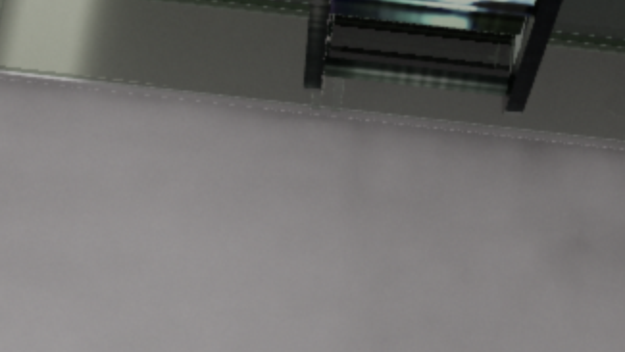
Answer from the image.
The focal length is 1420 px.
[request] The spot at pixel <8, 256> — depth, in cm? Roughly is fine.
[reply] 19
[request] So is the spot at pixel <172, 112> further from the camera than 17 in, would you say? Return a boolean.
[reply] False
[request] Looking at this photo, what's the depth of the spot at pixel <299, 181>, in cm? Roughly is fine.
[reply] 19
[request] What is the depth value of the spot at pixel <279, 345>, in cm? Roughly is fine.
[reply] 18
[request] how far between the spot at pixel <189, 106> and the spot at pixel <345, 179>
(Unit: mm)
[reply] 24
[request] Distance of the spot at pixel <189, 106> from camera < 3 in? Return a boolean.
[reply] False
